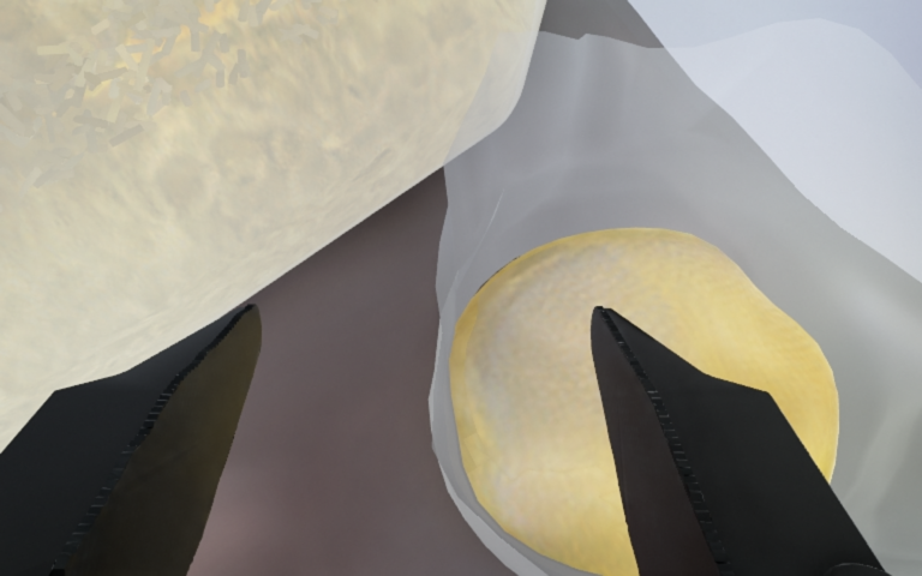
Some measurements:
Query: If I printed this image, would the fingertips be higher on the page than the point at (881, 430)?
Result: Yes.
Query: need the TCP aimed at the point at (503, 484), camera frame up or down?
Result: I'd say down.
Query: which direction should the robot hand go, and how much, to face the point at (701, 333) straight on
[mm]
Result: Move 74 mm right and 51 mm down.
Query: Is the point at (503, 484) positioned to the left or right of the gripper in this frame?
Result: Right, I think.
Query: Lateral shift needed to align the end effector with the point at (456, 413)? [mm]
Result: Should be 4 mm right.
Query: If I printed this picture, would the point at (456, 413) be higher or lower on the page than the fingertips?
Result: In the picture, the point at (456, 413) appears lower than the fingertips.
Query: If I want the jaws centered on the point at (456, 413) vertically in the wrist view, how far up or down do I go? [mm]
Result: The point at (456, 413) is 78 mm down.
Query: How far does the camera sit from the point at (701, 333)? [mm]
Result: About 217 mm from the camera.
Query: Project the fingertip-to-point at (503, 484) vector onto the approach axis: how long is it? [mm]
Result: I'd say 72 mm.
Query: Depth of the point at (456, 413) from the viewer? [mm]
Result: 228 mm from the camera.
